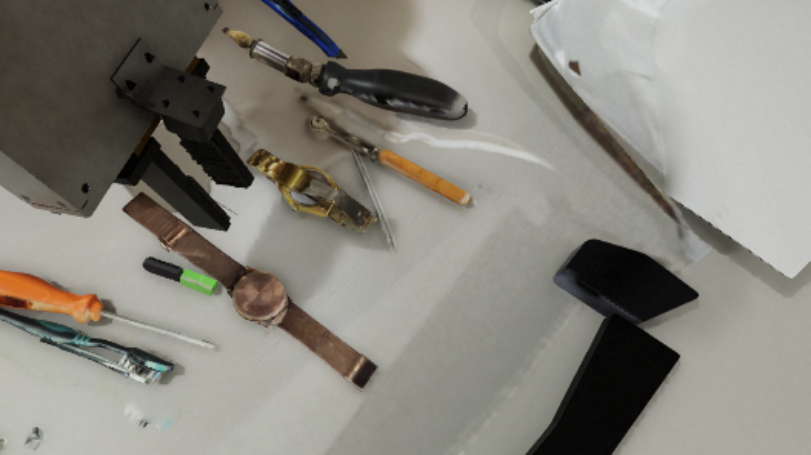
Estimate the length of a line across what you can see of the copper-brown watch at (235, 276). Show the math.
Real size ≈ 22.6 cm
Opposite edges: (140, 192), (364, 389)
Size in the image = √((364 - 140)² + (389 - 192)²) = 298 px
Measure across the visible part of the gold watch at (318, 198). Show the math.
Real size ≈ 10.5 cm
Opposite edges: (260, 149), (356, 231)
Size in the image = √((356 - 260)² + (231 - 149)²) = 126 px
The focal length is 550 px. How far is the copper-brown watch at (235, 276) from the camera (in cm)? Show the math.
Distance from the camera = focal length · real size / size in the image = 550 · 22.6 / 298 = 41.7 cm
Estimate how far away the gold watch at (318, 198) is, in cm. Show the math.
Distance from the camera = focal length · real size / size in the image = 550 · 10.5 / 126 = 45.8 cm
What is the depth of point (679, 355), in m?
0.421
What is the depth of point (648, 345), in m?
0.420
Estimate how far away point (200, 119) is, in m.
0.263
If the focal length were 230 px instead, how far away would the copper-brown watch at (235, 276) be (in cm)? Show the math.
Distance from the camera = focal length · real size / size in the image = 230 · 22.6 / 298 = 17.4 cm
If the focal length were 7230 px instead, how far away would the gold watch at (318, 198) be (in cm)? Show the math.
Distance from the camera = focal length · real size / size in the image = 7230 · 10.5 / 126 = 602.5 cm
